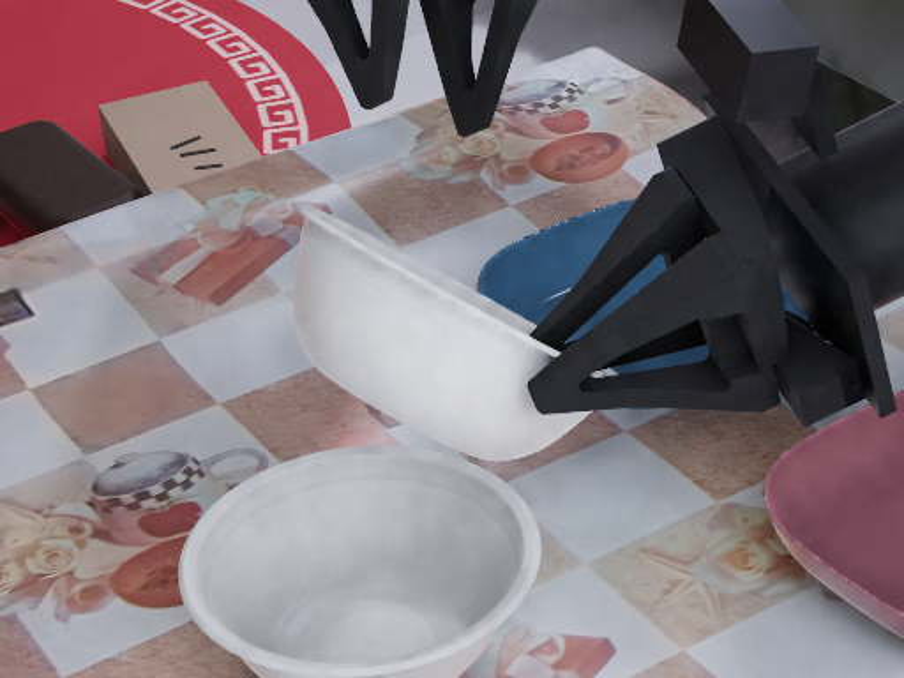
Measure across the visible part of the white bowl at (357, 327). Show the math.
Physical size ≈ 10.5 cm
Opposite edges: (295, 278), (570, 429)
Apparent size = sqrt((570 - 295)^2 + (429 - 278)^2) = 314 px
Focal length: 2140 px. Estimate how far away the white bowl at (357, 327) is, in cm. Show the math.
Distance from the camera = focal length * physical size / apparent size = 2140 * 10.5 / 314 = 71.6 cm
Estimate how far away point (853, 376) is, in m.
0.68
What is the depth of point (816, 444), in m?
0.87
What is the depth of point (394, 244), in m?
1.07
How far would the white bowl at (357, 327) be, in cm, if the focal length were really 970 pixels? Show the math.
Distance from the camera = focal length * physical size / apparent size = 970 * 10.5 / 314 = 32.4 cm
